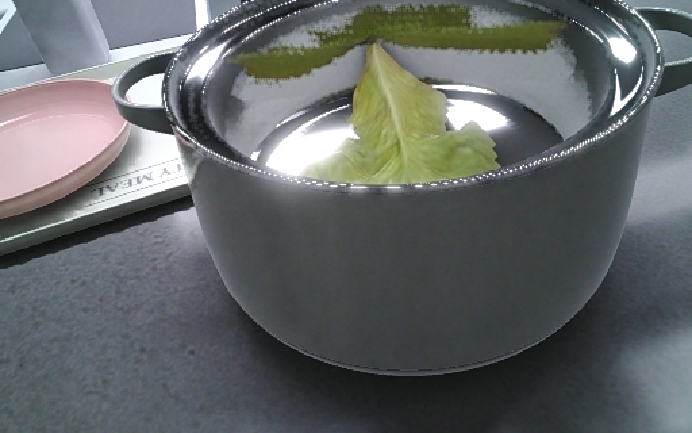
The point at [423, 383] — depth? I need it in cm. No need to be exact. 28
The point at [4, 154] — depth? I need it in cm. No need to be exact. 48
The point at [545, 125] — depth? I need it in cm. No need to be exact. 34
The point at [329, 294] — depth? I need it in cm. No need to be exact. 23
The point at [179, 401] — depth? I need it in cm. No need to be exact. 29
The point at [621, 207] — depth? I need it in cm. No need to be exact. 24
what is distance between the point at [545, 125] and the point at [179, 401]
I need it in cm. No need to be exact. 27
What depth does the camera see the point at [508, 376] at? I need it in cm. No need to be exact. 28
